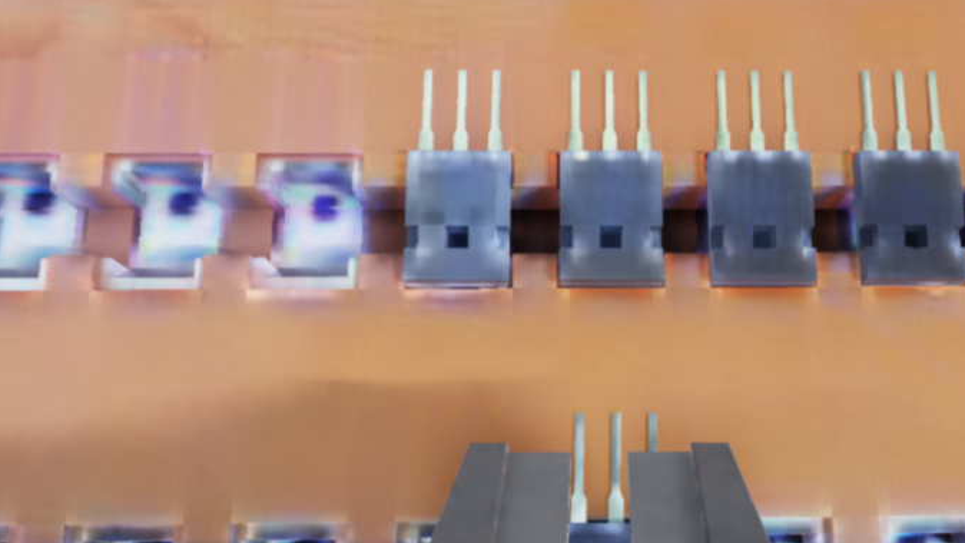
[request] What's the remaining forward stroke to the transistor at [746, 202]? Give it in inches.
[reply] Close to 2.0in.
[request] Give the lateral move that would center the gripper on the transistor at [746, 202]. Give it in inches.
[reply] 0.9in right, approximately.
